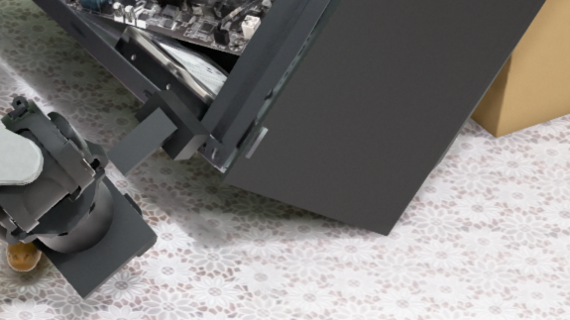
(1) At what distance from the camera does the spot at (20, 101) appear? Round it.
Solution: roughly 1.8m
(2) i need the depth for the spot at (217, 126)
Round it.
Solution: roughly 2.0m
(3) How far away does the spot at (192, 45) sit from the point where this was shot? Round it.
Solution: roughly 2.2m
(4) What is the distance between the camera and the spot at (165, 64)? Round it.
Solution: roughly 2.1m
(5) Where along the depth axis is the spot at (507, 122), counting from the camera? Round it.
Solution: roughly 2.2m
